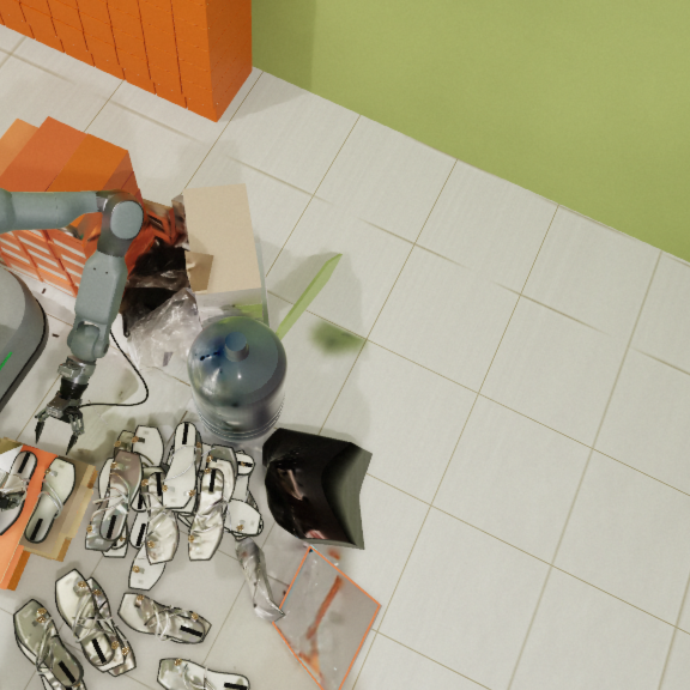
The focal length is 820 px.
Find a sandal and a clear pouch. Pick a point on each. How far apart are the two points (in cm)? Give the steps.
Sandal: at (177, 480), depth ~ 229.2 cm
Clear pouch: at (313, 605), depth ~ 231.3 cm
Difference in the image plane ~ 52.0 cm
Depth difference = 231.3 - 229.2 = 2.1 cm
Straight-line distance = sqrt(difference in the image plane**2 + depth difference**2) = sqrt(52.0**2 + 2.1**2) = 52.0 cm
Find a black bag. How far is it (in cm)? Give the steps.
Position in the image: (297, 465)
Opposite edges: (310, 543), (318, 434)
Size in the image = sqrt((318 - 310)**2 + (543 - 434)**2) = 109 px
Physical size ~ 31.4 cm
Depth = focal length * physical size / size in the image = 820 * 31.4 / 109 = 236.2 cm
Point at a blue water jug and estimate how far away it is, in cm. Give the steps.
Position in the image: (222, 374)
Opposite edges: (189, 379), (286, 379)
Size in the image = 286 - 189 = 97 px
Physical size ~ 25.6 cm
Depth = focal length * physical size / size in the image = 820 * 25.6 / 97 = 216.4 cm
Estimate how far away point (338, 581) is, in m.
2.346
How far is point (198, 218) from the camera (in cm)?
223.5
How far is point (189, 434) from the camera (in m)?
2.340
